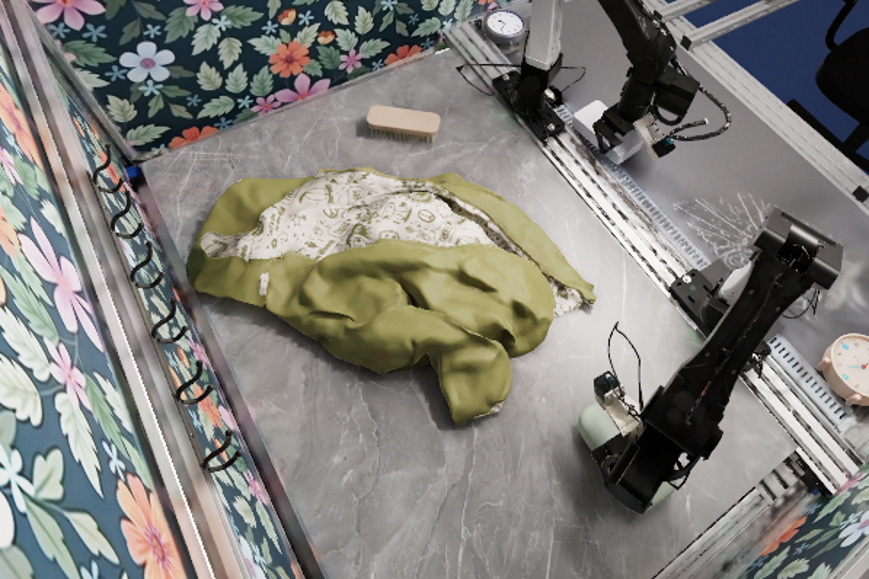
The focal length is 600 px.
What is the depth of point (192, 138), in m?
1.28
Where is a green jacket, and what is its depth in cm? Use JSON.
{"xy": [479, 298], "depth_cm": 100.4}
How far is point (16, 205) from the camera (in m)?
0.53
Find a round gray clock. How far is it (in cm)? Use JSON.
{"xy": [500, 19], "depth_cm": 145.2}
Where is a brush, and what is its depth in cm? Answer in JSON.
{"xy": [380, 121], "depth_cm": 124.0}
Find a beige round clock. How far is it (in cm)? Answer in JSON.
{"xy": [859, 374], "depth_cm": 103.6}
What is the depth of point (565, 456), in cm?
95.0
